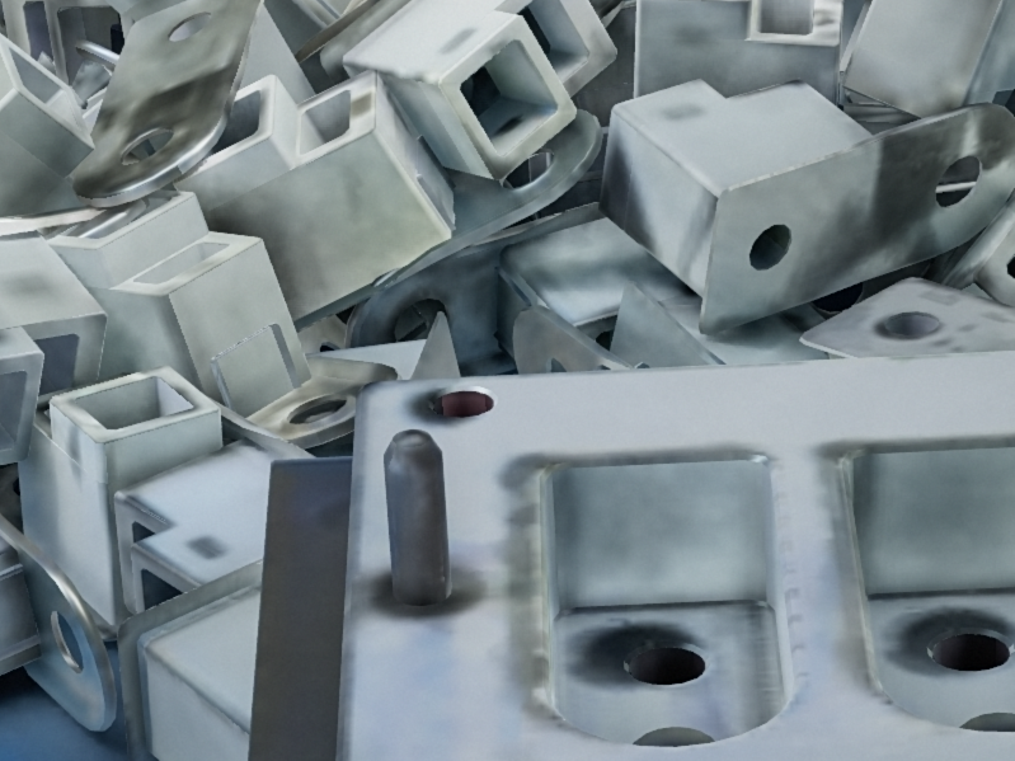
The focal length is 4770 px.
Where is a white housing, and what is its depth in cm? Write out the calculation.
Position in the image: (780, 231)
Opposite edges: (626, 232), (999, 105)
Apparent span = sqrt((999 - 626)^2 + (232 - 105)^2) = 394 px
Real span ≈ 4.5 cm
Depth = focal length * real span / apparent span = 4770 * 4.5 / 394 = 54.5 cm
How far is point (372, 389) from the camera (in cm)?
43.5
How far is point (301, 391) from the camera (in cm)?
53.4
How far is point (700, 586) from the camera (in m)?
0.424
